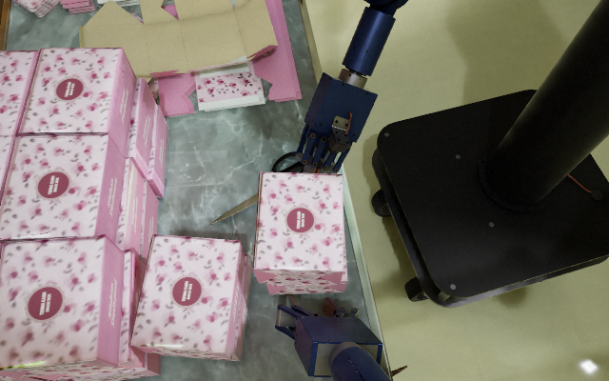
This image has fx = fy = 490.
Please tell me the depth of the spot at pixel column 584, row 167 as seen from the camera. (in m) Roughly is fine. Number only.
1.3
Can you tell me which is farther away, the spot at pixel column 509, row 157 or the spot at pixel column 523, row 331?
spot at pixel column 523, row 331
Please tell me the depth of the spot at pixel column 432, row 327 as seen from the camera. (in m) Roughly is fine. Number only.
1.4
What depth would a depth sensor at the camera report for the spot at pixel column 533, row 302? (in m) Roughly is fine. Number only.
1.5
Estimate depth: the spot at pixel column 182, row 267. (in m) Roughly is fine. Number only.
0.6
